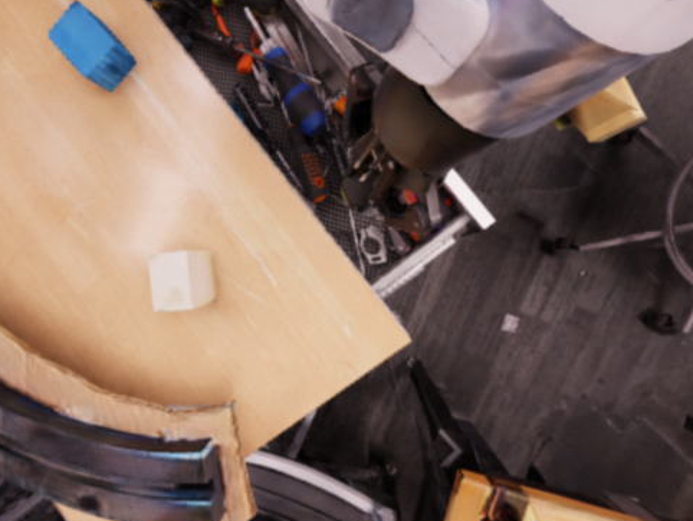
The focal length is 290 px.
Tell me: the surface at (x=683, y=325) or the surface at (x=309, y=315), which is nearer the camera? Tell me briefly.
Pretty sure it's the surface at (x=309, y=315).
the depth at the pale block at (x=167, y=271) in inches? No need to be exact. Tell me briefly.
Estimated at 9 in.
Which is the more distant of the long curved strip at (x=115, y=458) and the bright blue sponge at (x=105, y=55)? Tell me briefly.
The bright blue sponge is further.
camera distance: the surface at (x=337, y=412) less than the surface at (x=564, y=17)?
no
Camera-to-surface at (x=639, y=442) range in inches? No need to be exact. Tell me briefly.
Roughly 45 in from the viewpoint.
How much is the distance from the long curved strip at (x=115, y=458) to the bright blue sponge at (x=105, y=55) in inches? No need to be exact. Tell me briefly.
Close to 14 in.
